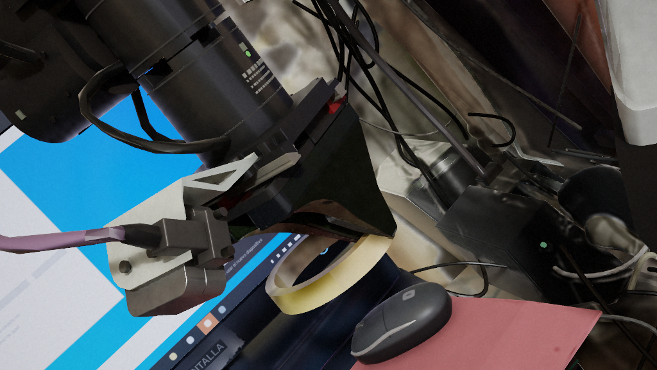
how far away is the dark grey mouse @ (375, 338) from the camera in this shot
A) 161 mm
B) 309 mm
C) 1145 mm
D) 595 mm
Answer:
D
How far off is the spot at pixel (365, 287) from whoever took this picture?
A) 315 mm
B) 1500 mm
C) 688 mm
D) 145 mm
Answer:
C
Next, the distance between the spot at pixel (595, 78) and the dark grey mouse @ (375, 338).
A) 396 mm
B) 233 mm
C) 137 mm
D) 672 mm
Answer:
A
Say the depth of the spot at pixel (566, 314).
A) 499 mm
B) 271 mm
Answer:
A
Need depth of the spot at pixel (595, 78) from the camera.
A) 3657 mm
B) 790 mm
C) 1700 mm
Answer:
B
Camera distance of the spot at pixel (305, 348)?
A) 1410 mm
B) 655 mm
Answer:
B
